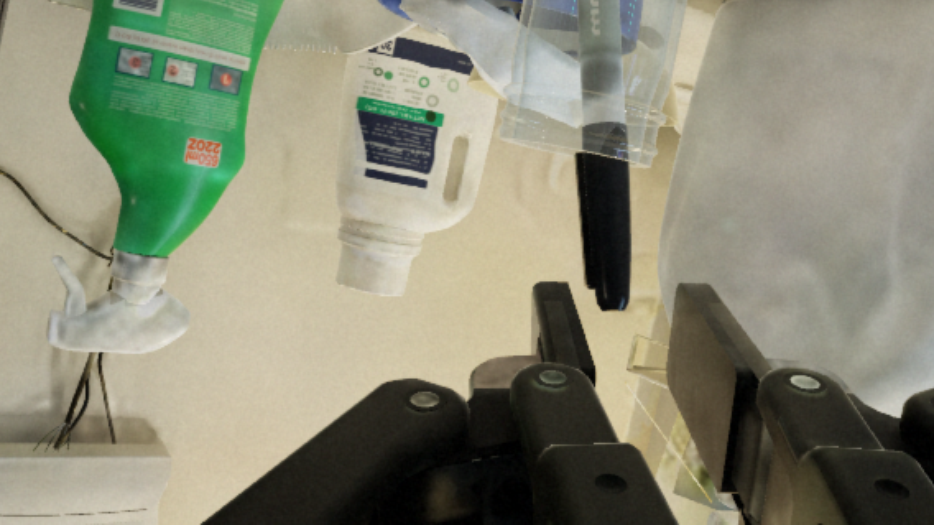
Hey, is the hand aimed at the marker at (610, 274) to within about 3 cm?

yes

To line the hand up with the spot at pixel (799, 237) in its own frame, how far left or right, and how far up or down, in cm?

10.9 cm to the right / 4.7 cm down

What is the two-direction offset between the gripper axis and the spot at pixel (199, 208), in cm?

19.5 cm to the left / 9.5 cm down

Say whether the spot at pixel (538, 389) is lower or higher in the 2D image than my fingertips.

lower

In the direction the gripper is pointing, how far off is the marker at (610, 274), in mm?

~51 mm

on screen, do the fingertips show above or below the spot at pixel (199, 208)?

below

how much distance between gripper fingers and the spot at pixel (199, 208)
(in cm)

~43.2 cm

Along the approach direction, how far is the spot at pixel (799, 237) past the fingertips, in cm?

~18.0 cm

